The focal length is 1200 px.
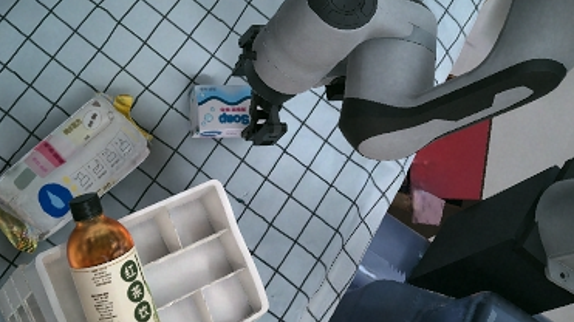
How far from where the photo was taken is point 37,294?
47.41 inches

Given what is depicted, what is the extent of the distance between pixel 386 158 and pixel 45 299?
0.383 meters

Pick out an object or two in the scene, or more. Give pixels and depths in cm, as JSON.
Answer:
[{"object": "brown tea bottle", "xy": [109, 287], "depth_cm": 114.5}]

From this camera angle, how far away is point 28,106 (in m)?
1.464

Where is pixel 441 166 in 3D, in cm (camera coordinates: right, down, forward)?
(28.1, 1.0, 216.9)

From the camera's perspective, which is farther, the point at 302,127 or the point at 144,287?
the point at 302,127

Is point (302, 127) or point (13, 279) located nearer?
point (13, 279)

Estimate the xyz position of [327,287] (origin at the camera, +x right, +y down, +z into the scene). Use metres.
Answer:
(0.053, 0.166, 1.575)

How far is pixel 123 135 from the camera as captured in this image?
56.77 inches

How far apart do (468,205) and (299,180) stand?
0.751m

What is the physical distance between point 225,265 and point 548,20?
43.3cm

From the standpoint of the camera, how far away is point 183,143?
152.1 centimetres

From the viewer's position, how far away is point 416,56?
126.3cm

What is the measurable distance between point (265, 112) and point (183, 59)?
0.164 meters

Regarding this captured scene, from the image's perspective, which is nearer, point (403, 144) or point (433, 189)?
point (403, 144)

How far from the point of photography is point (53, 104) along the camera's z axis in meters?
1.477

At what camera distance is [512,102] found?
1.188 metres

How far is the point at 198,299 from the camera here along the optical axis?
4.120ft
